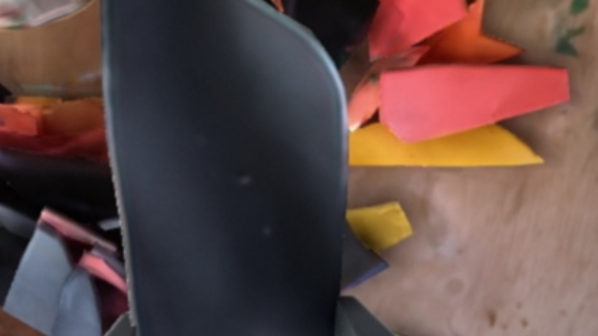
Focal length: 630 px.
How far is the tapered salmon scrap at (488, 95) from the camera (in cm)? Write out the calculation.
Actual size: about 6.9 cm
Edges: (380, 107), (569, 87)
Size in pixels = sqrt((569 - 380)^2 + (107 - 87)^2) = 190 px
Distance from the camera = focal length * actual size / size in pixels = 630 * 6.9 / 190 = 22.9 cm
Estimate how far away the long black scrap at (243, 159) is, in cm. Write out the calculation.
Actual size: about 3.5 cm
Edges: (111, 169), (348, 152)
Size in pixels = sqrt((348 - 111)^2 + (169 - 152)^2) = 238 px
Distance from the camera = focal length * actual size / size in pixels = 630 * 3.5 / 238 = 9.3 cm
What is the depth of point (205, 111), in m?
0.088
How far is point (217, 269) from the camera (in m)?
0.097
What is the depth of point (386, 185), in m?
0.262
